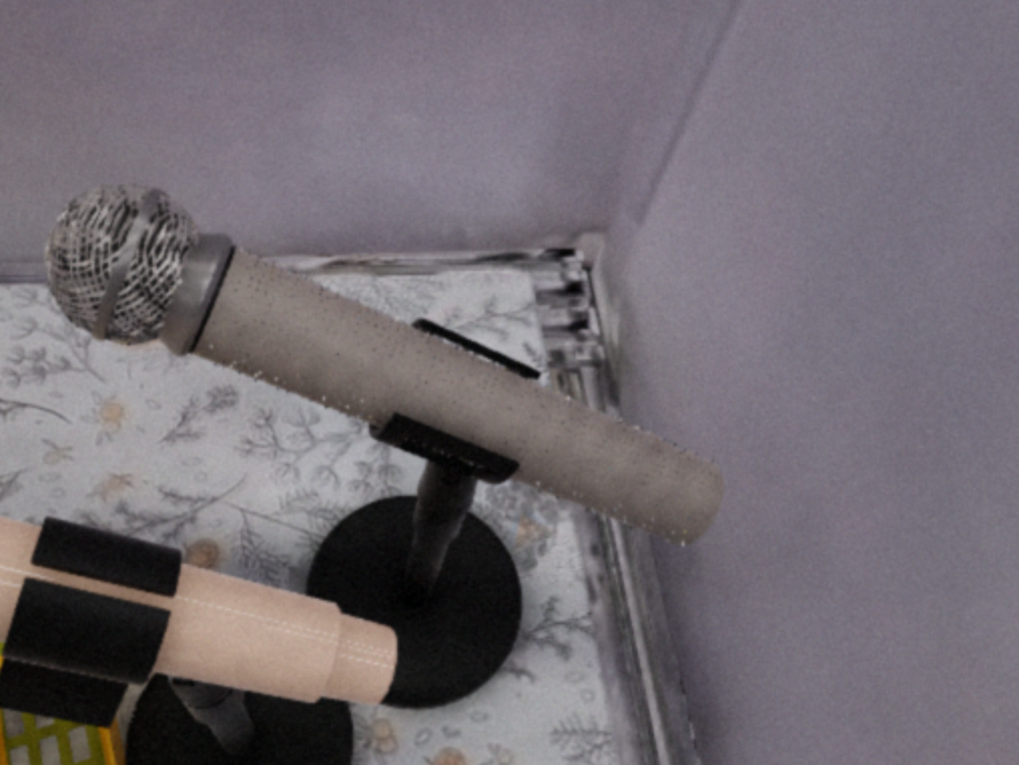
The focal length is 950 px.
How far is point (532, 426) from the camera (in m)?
0.305
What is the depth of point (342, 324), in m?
0.289
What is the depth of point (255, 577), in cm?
51.9
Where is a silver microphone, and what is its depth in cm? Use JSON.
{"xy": [141, 237], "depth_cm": 26.5}
